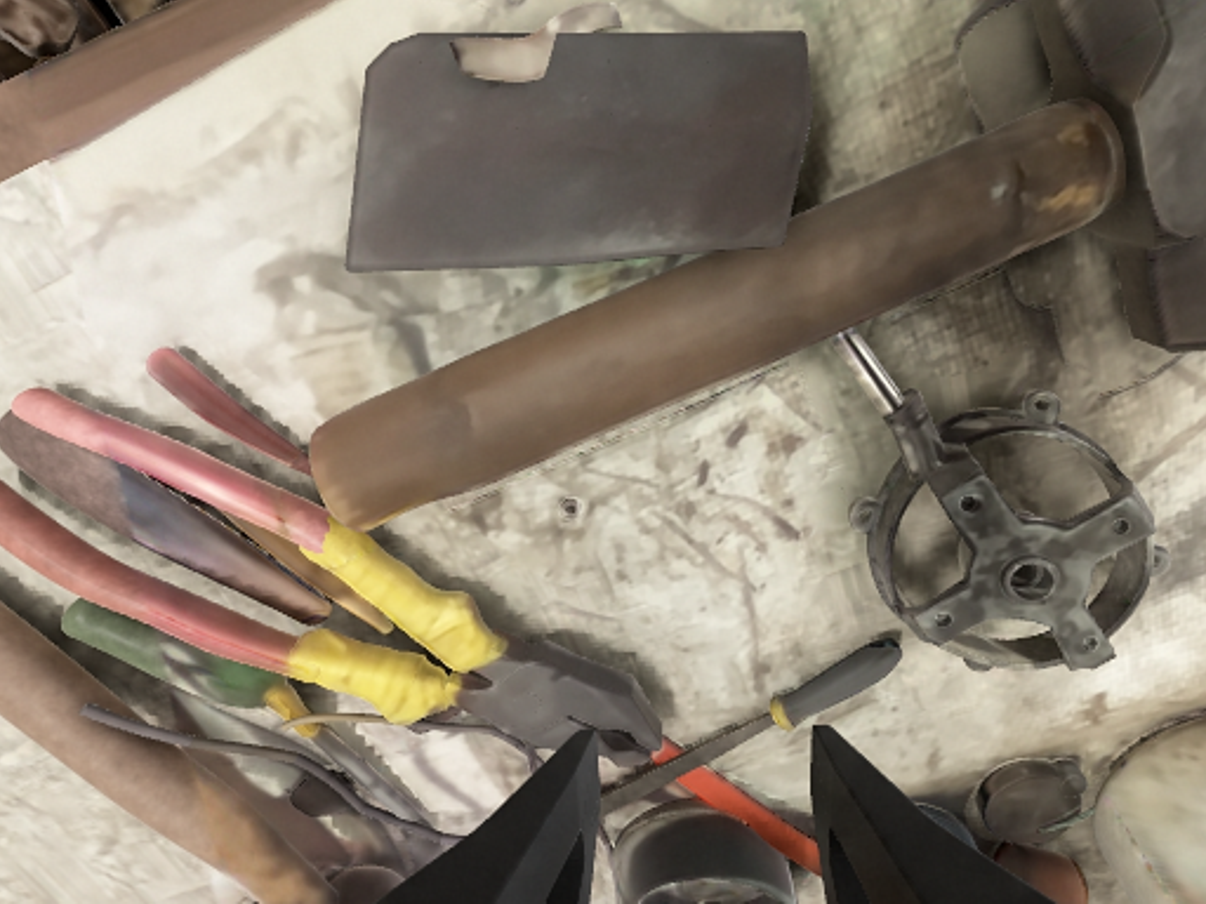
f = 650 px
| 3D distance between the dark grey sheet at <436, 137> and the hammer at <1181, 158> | 18.7 centimetres |
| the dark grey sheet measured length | 12.2 centimetres |
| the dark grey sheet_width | 6.0 centimetres |
